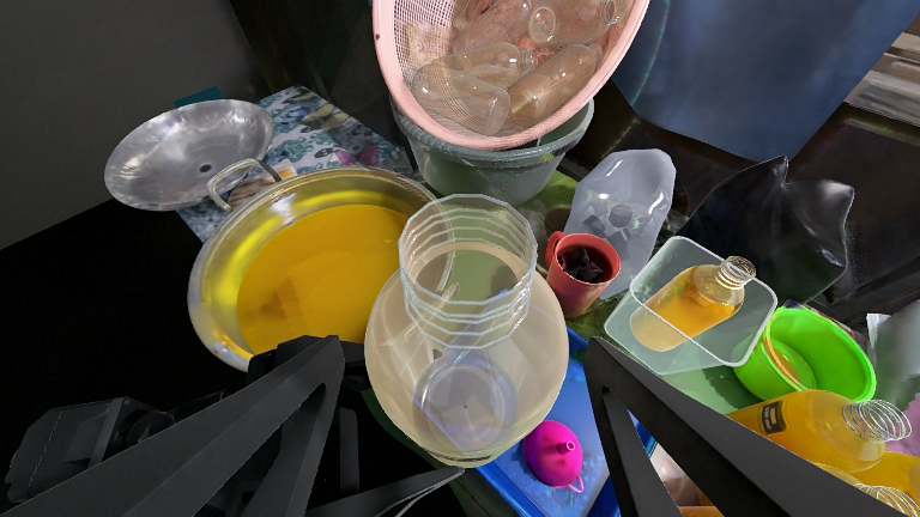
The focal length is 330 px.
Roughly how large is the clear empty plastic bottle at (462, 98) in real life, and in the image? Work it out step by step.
Real size ≈ 16.7 cm
Edges: (403, 73), (506, 117)
Size in pixels = √((506 - 403)² + (117 - 73)²) = 112 px
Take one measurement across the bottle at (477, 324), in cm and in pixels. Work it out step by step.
Real size ≈ 5.3 cm
Edges: (366, 366), (555, 296)
Size in pixels = √((555 - 366)² + (366 - 296)²) = 202 px
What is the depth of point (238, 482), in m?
0.151
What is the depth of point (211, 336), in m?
0.300
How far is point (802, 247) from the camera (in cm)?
35.1
